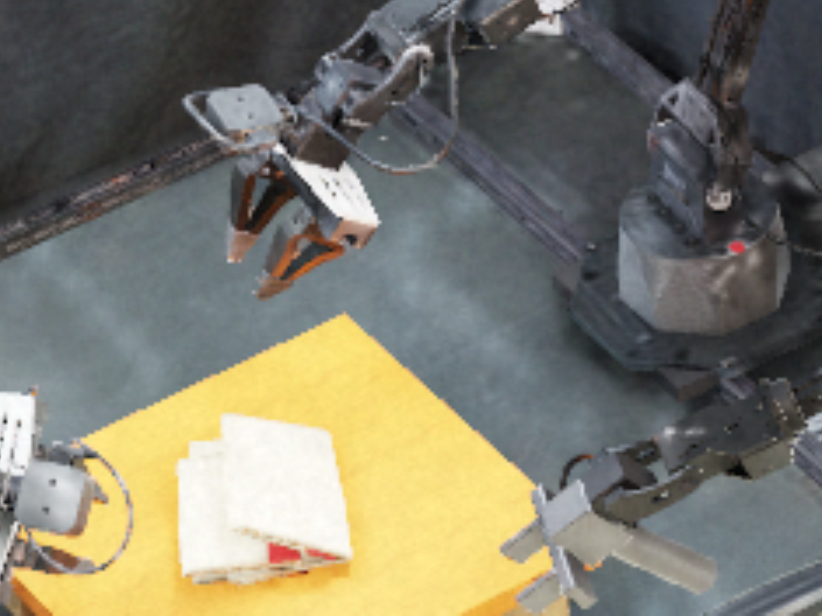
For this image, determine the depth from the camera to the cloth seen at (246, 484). It's roughly 4.35m from the lens.
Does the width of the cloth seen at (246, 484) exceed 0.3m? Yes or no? no
